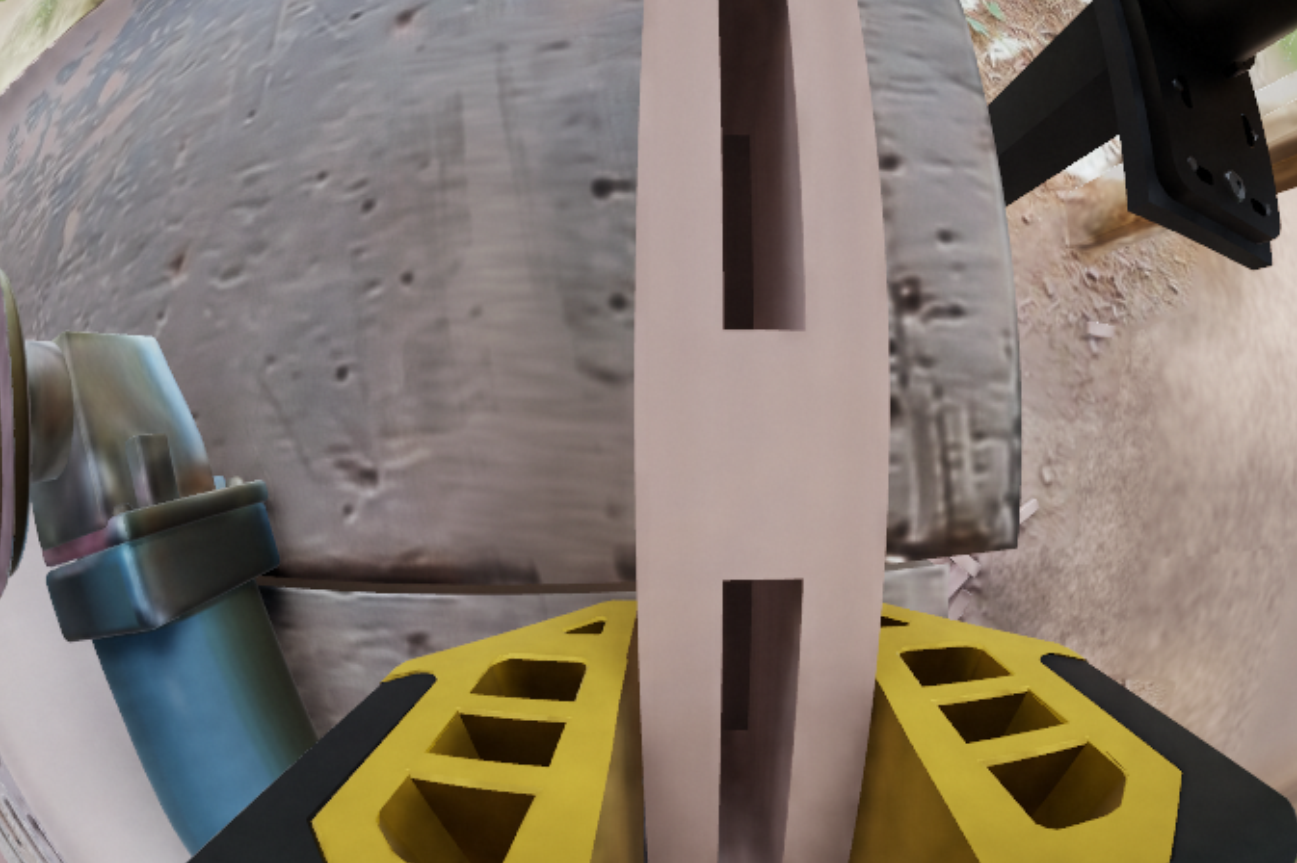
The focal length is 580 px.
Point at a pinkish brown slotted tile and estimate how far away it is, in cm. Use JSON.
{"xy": [766, 18], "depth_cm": 5.9}
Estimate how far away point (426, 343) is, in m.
0.14
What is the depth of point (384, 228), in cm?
14.3
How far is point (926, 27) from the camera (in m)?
0.14
